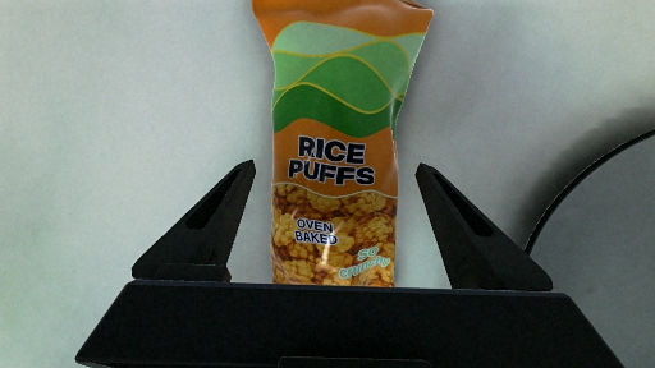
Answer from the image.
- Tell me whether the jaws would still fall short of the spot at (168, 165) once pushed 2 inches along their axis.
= Nope
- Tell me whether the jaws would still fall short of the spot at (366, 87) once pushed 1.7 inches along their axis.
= Nope
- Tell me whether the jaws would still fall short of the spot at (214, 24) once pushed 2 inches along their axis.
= Yep
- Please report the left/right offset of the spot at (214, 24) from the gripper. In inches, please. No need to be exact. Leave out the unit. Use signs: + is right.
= -3
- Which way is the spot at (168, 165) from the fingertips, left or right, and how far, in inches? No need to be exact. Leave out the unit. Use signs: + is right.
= -5
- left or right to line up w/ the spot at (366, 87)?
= right
